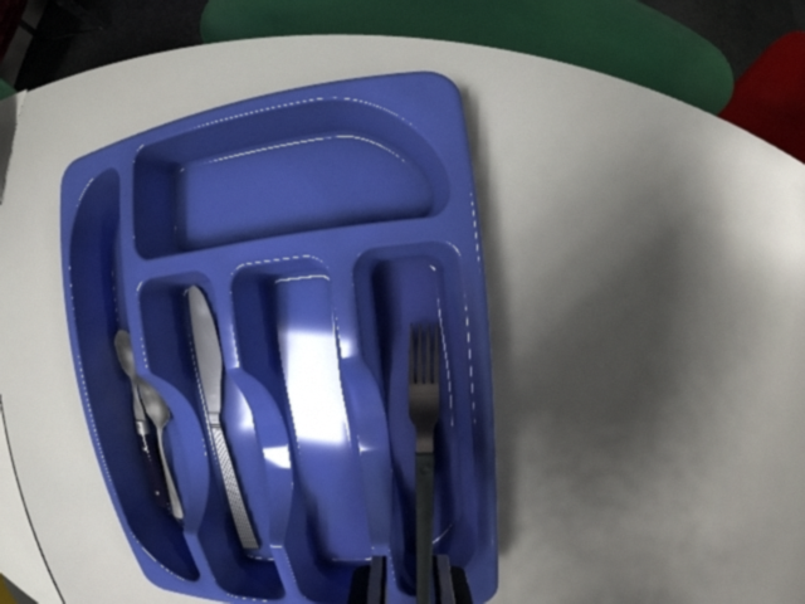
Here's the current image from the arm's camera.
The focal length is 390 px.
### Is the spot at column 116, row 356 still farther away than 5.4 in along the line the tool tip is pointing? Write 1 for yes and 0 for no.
0

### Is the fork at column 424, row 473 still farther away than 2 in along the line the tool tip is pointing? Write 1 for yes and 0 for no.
1

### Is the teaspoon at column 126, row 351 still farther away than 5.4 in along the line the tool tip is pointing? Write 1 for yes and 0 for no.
0

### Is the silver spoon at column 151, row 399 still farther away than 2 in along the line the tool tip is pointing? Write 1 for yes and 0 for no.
1

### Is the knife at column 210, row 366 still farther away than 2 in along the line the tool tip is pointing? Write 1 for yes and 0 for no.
1

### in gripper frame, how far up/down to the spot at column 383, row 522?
down: 0.6 in

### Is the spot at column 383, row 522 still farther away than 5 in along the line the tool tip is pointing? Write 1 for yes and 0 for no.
0

